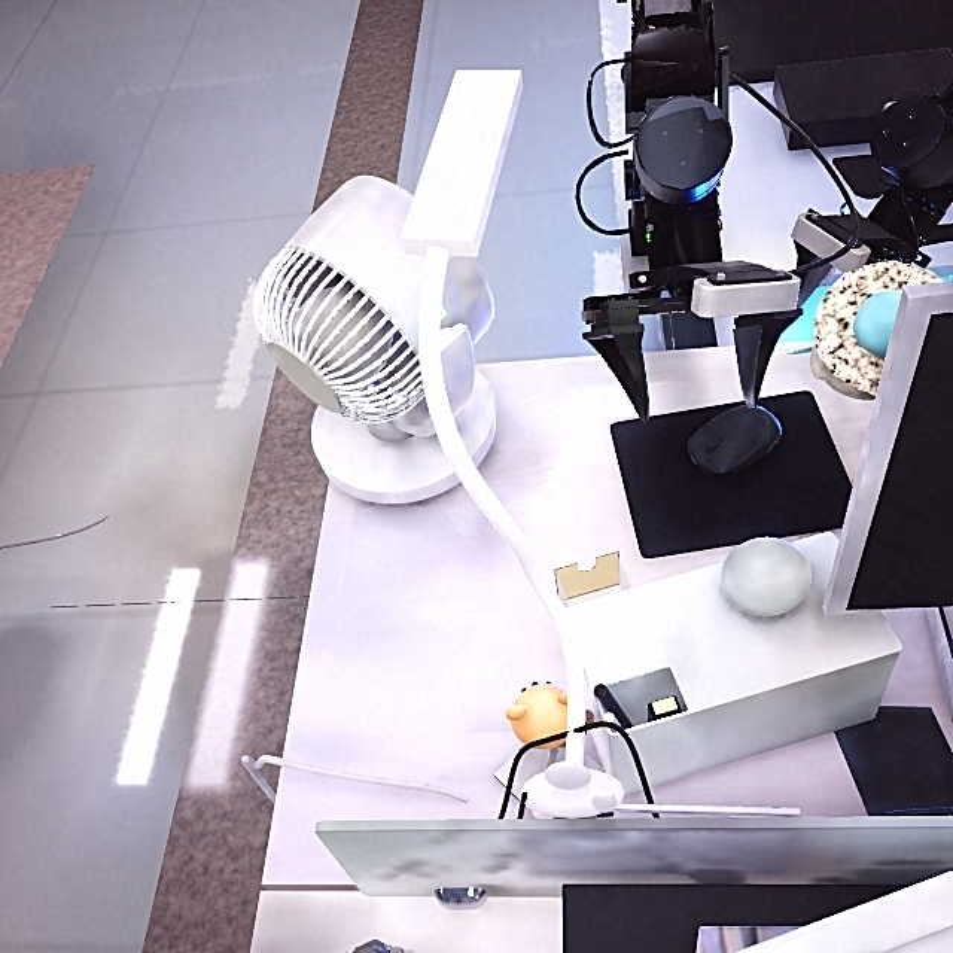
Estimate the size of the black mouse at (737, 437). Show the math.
Real size: about 9.5 cm
Edges: (692, 460), (776, 418)
Size in the image = sqrt((776 - 692)^2 + (460 - 418)^2) = 94 px
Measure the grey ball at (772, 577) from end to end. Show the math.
Real size: about 6.7 cm
Edges: (720, 577), (811, 577)
Size in the image = 811 - 720 = 91 px
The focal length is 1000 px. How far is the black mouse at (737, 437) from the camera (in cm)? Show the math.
Distance = focal length * real size / size in the image = 1000 * 9.5 / 94 = 101.1 cm
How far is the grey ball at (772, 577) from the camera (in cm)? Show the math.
Distance = focal length * real size / size in the image = 1000 * 6.7 / 91 = 73.6 cm
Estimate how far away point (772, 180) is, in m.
1.292
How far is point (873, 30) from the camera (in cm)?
143.8
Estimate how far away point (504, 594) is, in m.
0.960
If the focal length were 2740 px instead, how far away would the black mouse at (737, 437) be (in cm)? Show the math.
Distance = focal length * real size / size in the image = 2740 * 9.5 / 94 = 276.9 cm
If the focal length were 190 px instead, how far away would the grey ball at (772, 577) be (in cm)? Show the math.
Distance = focal length * real size / size in the image = 190 * 6.7 / 91 = 14.0 cm
